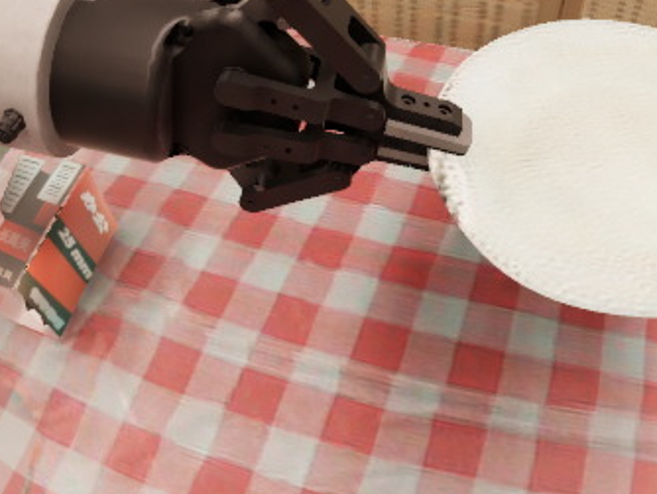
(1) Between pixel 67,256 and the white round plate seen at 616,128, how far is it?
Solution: 0.35 m
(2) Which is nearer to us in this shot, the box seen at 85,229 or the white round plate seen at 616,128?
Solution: the white round plate
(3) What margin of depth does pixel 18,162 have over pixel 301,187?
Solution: 0.13 m
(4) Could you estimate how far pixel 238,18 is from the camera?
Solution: 0.20 m
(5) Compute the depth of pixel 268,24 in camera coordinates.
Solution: 0.22 m
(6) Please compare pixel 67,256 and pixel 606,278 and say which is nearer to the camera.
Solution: pixel 606,278
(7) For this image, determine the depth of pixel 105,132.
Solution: 0.22 m
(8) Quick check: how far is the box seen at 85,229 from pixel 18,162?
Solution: 0.08 m
